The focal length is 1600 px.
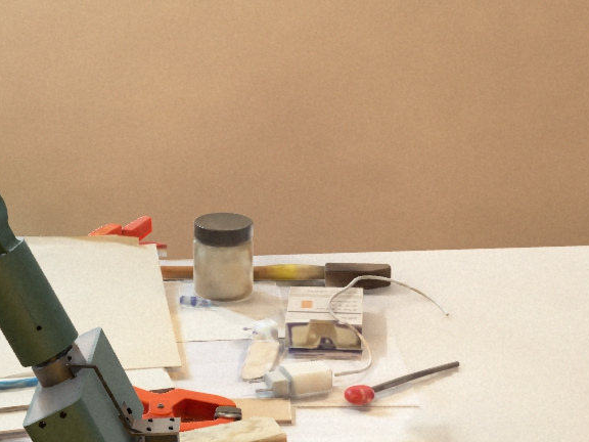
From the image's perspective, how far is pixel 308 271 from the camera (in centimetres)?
182.8

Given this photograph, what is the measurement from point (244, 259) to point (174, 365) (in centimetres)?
22.2

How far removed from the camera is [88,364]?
1.135m

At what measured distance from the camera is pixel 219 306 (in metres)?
1.760

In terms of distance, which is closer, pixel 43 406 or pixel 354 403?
pixel 43 406

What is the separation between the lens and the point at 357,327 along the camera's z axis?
164.2cm

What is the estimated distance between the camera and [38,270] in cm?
112.9

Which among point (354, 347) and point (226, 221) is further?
point (226, 221)

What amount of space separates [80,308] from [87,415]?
62.9cm

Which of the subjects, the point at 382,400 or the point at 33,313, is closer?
the point at 33,313

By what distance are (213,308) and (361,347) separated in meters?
0.191

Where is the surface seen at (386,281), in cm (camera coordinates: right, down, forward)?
(10.4, 6.9, 181.8)

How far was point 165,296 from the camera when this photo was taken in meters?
1.736

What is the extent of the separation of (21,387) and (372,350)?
1.194 feet

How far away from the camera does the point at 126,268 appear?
1799mm

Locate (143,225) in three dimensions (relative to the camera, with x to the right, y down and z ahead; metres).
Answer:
(-0.183, 0.006, 1.931)

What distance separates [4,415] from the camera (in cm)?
147.5

